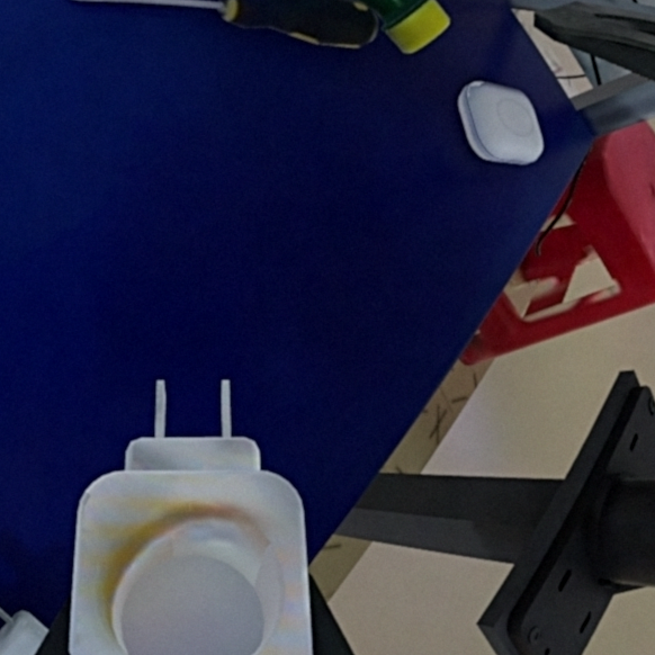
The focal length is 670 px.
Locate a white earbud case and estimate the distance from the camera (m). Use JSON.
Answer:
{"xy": [505, 122], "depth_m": 0.360}

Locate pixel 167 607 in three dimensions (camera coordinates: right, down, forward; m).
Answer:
(-0.027, 0.048, 0.105)

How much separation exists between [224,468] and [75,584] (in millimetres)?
42

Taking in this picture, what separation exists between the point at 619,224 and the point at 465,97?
0.69 metres

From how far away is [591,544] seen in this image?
0.34 metres

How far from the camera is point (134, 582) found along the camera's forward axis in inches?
4.16

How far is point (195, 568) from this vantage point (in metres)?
0.11

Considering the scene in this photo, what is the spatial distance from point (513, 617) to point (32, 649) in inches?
9.58

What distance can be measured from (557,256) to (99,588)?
146.2 cm

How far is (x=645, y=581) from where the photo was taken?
0.33 meters

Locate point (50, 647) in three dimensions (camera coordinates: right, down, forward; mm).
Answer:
(-38, 44, 79)

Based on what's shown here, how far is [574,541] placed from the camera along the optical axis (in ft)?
1.12

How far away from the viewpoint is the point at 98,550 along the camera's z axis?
3.42 inches

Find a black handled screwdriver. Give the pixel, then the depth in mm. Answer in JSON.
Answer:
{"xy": [323, 26], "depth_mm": 291}

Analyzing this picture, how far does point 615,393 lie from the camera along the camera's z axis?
1.369 feet

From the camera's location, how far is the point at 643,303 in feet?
3.37

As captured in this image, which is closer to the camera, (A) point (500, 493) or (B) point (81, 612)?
(B) point (81, 612)

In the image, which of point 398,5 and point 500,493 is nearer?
point 398,5
